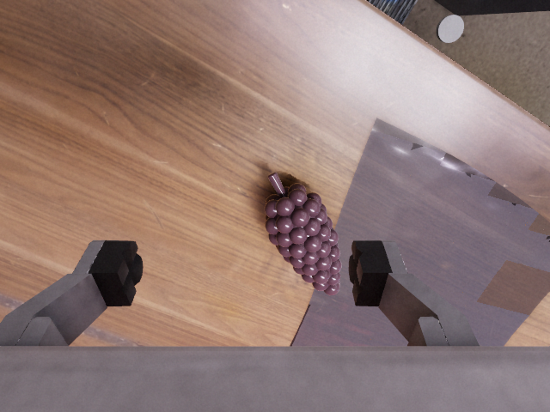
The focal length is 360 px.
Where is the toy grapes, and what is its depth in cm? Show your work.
Pixel: (308, 245)
Edge pixels: (275, 245), (331, 221)
Size in pixels = √((331 - 275)² + (245 - 221)²) = 61 px
Actual size ≈ 5.8 cm
Distance from the camera = focal length · actual size / size in pixels = 360 · 5.8 / 61 = 34.2 cm
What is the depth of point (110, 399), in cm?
7.7
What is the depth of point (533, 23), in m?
1.08
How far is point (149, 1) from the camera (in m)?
0.30
